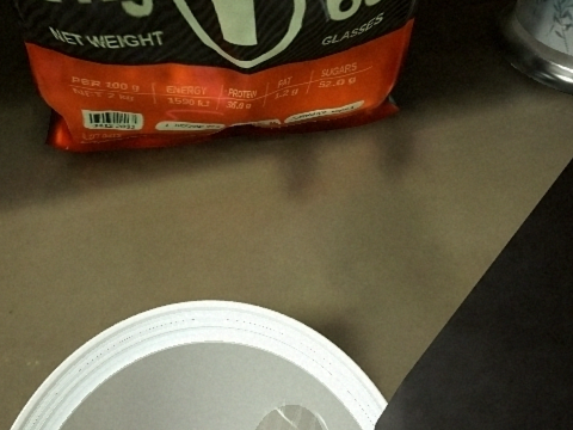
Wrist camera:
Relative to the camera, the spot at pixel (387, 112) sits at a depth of 45 cm.
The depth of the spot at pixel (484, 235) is 39 cm.
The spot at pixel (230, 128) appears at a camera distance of 42 cm.
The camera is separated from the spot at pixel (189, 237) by 37 cm.
